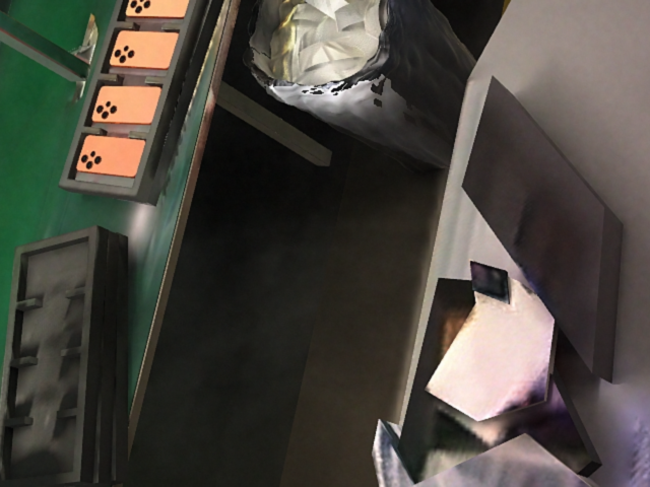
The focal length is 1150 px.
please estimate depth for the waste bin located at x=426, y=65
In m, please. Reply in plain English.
From the lens, the waste bin located at x=426, y=65 is about 2.40 m away.

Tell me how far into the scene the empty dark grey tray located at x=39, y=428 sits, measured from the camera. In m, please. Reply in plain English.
From the look of it, the empty dark grey tray located at x=39, y=428 is 2.14 m from the camera.

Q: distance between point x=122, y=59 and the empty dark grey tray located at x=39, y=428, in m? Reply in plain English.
A string stretched from point x=122, y=59 to the empty dark grey tray located at x=39, y=428 would measure 0.76 m.

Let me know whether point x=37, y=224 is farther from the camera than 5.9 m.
nope

